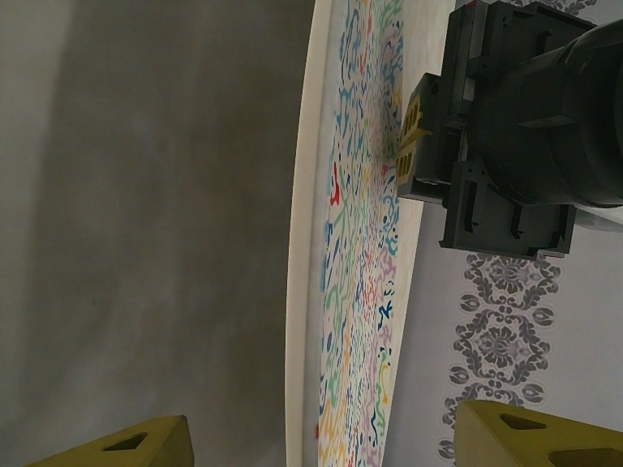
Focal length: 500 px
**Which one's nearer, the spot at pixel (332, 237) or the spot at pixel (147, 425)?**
spot at pixel (147, 425)

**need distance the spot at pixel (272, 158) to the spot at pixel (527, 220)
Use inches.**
4.4

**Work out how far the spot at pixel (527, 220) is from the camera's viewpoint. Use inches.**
8.1

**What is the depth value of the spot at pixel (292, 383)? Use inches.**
2.8

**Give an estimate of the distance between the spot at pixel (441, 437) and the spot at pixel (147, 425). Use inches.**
14.7

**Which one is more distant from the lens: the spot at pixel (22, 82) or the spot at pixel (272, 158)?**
spot at pixel (272, 158)

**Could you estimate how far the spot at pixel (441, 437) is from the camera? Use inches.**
15.9

